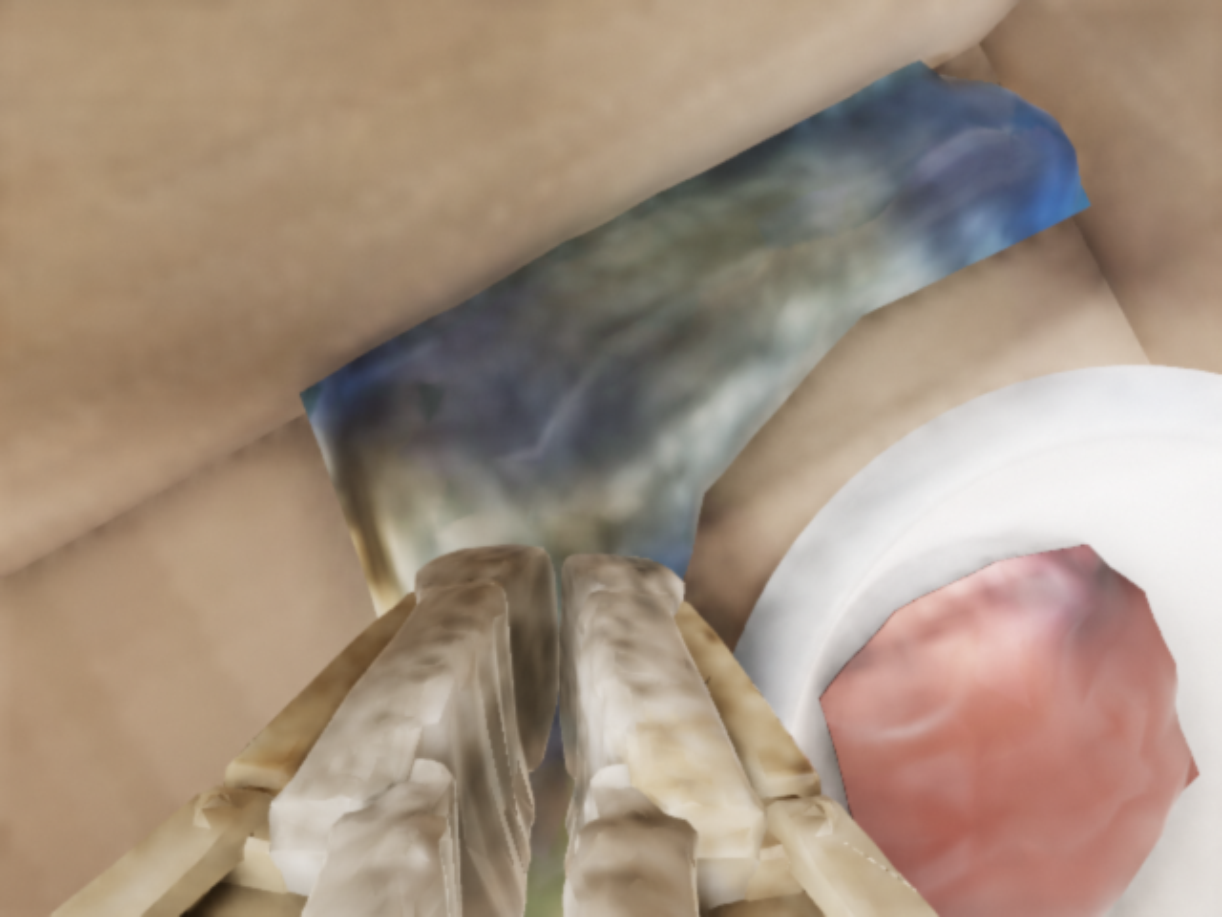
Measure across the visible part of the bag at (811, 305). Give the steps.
Physical size ~ 14.6 cm
Endpoints: (359, 558), (1076, 158)
Apparent size = sqrt((1076 - 359)**2 + (558 - 158)**2) = 821 px
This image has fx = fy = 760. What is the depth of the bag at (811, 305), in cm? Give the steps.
Distance from the camera = focal length * physical size / apparent size = 760 * 14.6 / 821 = 13.5 cm
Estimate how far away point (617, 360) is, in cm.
11.9
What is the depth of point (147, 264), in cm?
6.9
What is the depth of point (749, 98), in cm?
11.6
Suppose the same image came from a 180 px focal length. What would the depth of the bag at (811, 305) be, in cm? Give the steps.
Distance from the camera = focal length * physical size / apparent size = 180 * 14.6 / 821 = 3.2 cm
